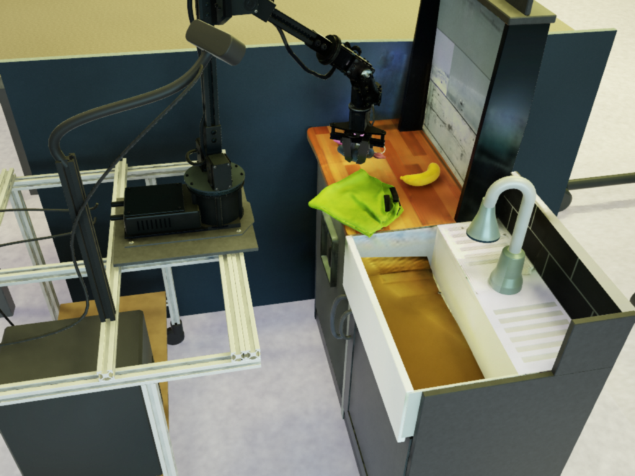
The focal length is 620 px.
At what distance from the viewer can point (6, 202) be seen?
112.3 cm

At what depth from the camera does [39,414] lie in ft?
3.03

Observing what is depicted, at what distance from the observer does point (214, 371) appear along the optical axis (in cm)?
85.3

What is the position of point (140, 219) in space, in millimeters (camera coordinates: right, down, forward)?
(-281, -29, 981)

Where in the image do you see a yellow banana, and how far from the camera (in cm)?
(430,176), 116.4 cm

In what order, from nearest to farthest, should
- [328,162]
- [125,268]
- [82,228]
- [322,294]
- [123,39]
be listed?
[82,228], [125,268], [328,162], [123,39], [322,294]

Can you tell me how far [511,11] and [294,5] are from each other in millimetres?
766

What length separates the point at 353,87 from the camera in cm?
103.5

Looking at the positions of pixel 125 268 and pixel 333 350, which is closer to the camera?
pixel 125 268

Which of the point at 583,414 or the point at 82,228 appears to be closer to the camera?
the point at 82,228

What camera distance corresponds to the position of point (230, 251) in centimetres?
99.0

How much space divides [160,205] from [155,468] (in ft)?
1.50

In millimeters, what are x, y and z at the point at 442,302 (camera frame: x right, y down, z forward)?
(215, 112, 1064)

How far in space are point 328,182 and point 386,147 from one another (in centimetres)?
18.0

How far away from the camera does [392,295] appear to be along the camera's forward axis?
3.527ft

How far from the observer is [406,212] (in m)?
1.11

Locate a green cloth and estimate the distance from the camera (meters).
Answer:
(377,207), 1.101 meters

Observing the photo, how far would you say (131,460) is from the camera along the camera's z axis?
1039mm

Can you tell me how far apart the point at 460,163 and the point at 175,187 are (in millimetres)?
531
